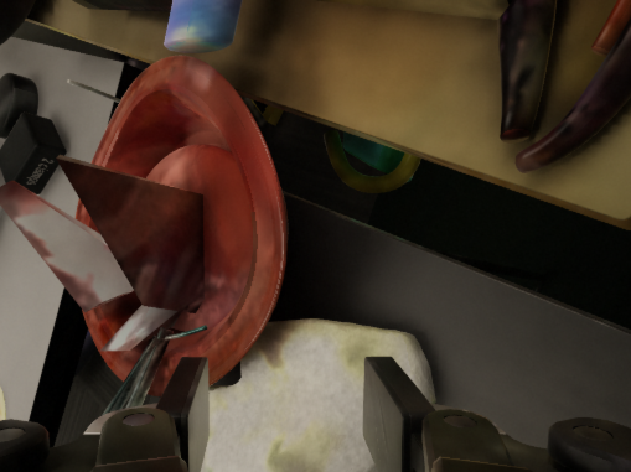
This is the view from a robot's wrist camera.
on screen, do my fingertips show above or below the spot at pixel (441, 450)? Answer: above
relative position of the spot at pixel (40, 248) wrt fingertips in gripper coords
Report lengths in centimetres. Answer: left: 12.3, then up: 2.7, then forward: 13.8
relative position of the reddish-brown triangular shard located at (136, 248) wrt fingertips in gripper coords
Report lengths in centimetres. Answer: left: 6.6, then up: 2.9, then forward: 11.0
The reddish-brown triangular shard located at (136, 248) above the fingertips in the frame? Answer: yes
